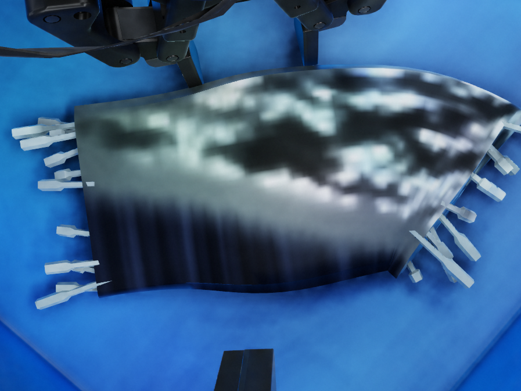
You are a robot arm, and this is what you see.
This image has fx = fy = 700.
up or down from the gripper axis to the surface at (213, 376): down
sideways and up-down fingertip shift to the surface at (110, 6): left: 6.5 cm, up: 9.1 cm
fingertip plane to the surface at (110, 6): 14.4 cm
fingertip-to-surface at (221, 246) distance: 14.8 cm
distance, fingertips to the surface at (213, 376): 17.9 cm
